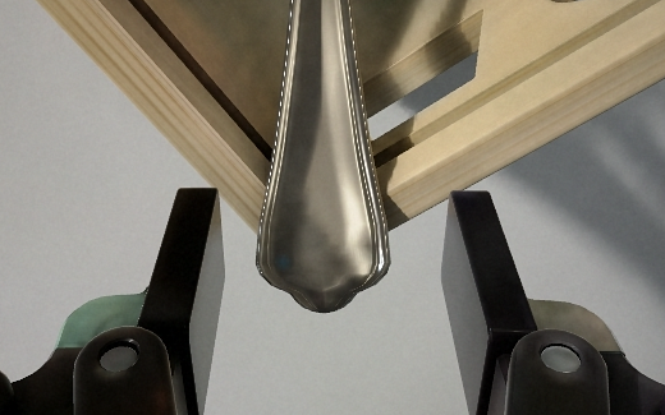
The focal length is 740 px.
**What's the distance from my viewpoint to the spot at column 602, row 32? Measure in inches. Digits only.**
5.8

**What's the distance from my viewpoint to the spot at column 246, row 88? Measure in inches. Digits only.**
6.6

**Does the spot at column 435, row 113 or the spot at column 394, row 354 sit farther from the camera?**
spot at column 394, row 354

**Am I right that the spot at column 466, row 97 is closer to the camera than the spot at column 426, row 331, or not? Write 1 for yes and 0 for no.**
1

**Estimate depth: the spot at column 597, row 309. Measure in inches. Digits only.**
13.8

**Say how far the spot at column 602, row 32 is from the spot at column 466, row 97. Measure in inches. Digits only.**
1.2

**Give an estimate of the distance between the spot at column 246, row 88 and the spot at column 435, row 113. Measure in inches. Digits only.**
1.7

